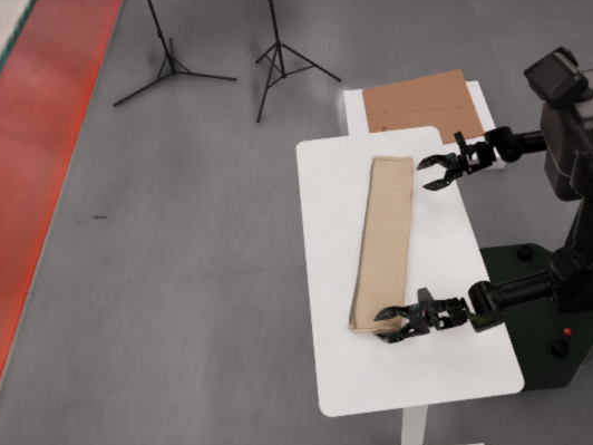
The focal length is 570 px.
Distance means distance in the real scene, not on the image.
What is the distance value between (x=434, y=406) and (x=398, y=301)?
822 millimetres

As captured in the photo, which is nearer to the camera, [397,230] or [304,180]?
[397,230]

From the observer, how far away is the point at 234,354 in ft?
8.843

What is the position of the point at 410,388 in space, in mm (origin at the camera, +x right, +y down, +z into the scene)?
(334, 485, 1641)

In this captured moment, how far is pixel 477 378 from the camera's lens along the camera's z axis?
5.359 feet

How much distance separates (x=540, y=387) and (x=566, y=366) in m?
0.183

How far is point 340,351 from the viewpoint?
174.8cm

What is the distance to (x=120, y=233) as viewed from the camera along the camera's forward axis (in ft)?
10.810

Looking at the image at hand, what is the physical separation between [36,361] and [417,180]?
78.82 inches

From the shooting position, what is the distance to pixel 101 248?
3242 mm

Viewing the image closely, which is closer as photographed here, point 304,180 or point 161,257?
point 304,180

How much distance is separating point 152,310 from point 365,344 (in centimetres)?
149.6

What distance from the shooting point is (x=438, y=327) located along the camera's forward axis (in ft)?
5.477

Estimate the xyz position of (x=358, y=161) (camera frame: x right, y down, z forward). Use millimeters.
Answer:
(251, -247, 2295)

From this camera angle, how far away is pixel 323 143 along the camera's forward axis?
238.9cm

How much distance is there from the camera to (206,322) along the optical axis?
282.9cm

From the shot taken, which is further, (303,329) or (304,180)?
(303,329)
